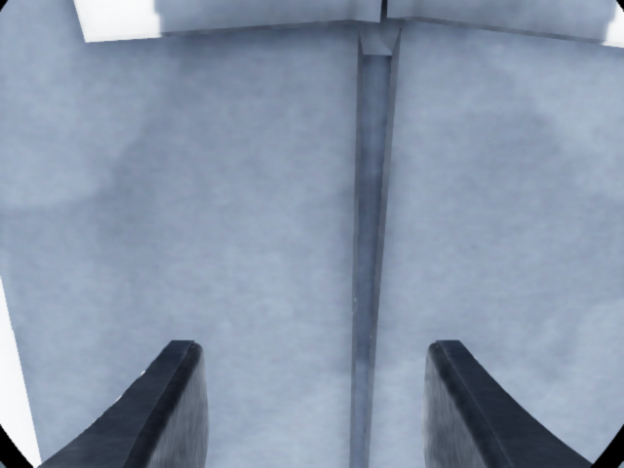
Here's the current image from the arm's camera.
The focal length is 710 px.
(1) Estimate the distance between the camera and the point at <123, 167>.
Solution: 15.2 centimetres
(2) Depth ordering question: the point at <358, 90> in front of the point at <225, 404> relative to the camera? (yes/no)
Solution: yes
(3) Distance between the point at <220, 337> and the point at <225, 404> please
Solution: 2.0 centimetres
